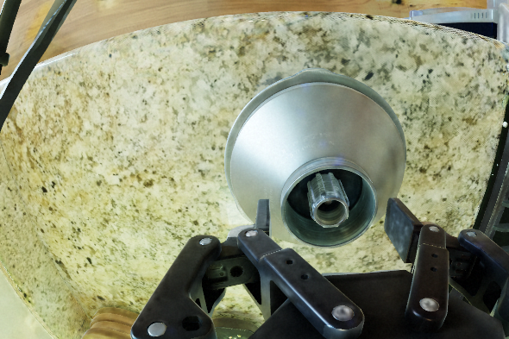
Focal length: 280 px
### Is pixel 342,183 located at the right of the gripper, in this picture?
yes

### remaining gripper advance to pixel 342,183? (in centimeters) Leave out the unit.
1.6

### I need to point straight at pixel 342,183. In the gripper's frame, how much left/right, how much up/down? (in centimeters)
1.1 right / 1.0 up

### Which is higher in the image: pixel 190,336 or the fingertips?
the fingertips

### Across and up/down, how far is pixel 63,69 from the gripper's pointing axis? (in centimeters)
29.4 left / 11.8 up

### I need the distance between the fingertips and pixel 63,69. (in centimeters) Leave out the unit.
34.6

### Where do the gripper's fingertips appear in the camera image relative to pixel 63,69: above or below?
below

